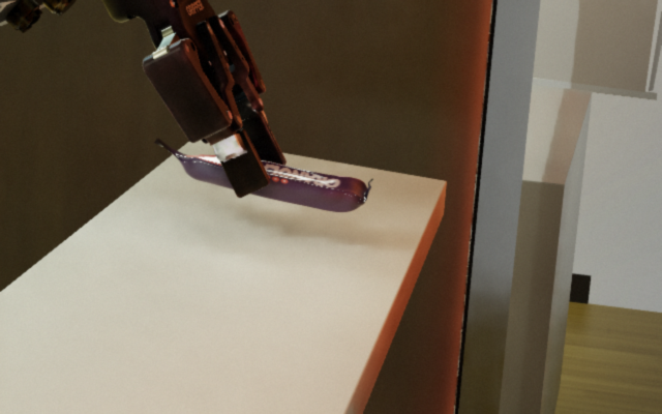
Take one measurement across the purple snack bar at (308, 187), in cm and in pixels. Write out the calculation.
Real span ≈ 6.0 cm
Edges: (270, 181), (367, 198)
Apparent span = √((367 - 270)² + (198 - 181)²) = 98 px
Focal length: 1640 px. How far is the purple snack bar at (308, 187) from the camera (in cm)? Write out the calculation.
Distance from the camera = focal length × real span / apparent span = 1640 × 6.0 / 98 = 100.4 cm
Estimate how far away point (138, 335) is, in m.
0.803
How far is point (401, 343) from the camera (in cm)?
145.9
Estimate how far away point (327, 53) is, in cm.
141.1
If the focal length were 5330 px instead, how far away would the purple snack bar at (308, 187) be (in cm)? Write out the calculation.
Distance from the camera = focal length × real span / apparent span = 5330 × 6.0 / 98 = 326.3 cm
